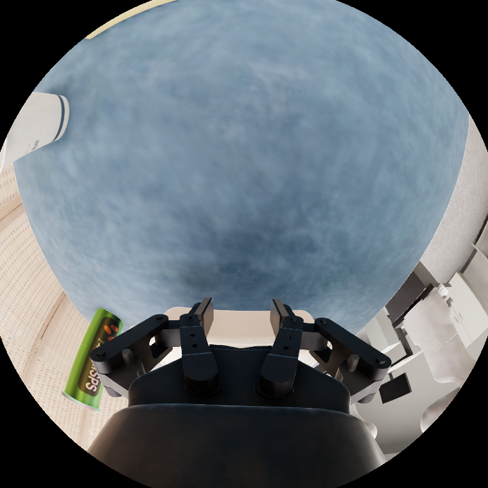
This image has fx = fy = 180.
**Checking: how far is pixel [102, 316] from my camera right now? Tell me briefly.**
The distance from the camera to pixel [102, 316] is 25 cm.

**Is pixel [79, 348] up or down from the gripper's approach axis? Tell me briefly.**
The gripper should go down.

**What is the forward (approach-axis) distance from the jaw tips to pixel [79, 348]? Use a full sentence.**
For the fingertips to be even with pixel [79, 348], the arm must advance 3 cm.

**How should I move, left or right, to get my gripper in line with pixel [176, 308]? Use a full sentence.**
Aligning the TCP with pixel [176, 308] requires a shift to the left.

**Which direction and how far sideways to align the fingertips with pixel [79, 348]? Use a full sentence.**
Compared with the fingertips, pixel [79, 348] sits off to the side by 30 cm left.

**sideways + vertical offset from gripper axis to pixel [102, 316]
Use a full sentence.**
The sideways and vertical offset from the gripper's axis to pixel [102, 316] is 27 cm left and 9 cm down.

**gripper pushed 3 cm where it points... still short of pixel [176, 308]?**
no

